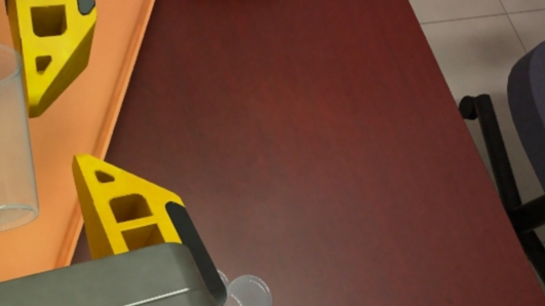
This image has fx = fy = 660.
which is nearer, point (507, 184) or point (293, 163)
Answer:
Point (293, 163)
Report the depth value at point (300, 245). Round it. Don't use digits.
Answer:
Eighteen inches
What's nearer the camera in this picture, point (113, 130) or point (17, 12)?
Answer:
Point (17, 12)
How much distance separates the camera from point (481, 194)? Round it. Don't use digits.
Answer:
Twenty-one inches
